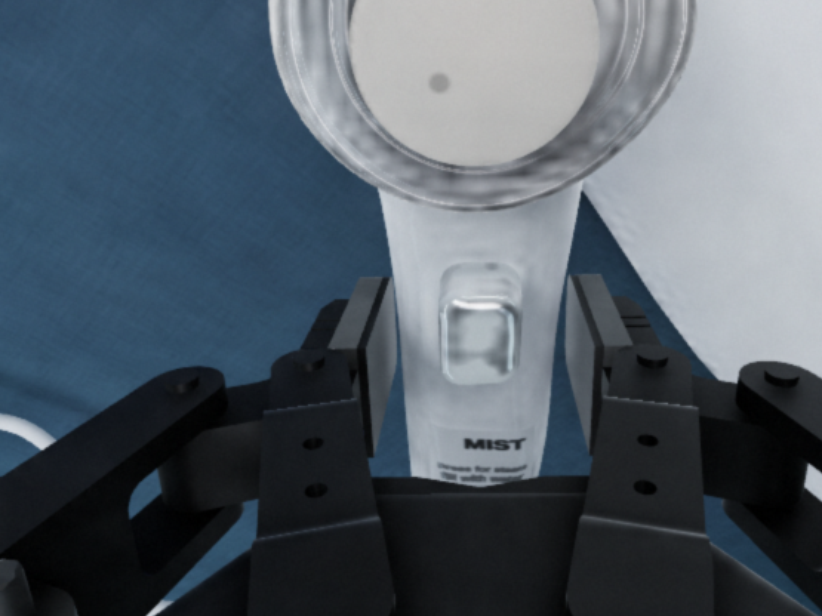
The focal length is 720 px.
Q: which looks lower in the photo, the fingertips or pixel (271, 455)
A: pixel (271, 455)
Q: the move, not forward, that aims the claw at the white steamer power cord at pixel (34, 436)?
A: left: 17.9 centimeters, then down: 9.9 centimeters
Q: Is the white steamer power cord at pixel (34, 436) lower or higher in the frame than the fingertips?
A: lower
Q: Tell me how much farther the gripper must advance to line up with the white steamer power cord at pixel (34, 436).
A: approx. 10.5 centimeters
